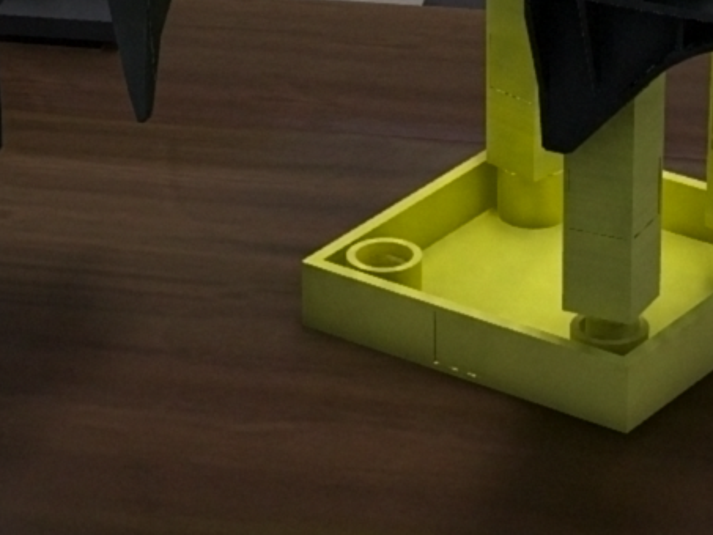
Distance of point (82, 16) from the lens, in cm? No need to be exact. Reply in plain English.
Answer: Its depth is about 177 centimetres.
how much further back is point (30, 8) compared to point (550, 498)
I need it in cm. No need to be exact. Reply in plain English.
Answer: 41 centimetres more distance.
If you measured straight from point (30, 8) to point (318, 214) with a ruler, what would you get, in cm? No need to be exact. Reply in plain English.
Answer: roughly 25 centimetres
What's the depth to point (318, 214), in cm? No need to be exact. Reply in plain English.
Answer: Depth: 161 centimetres.
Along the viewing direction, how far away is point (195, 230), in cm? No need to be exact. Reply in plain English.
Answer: Maybe 159 centimetres.
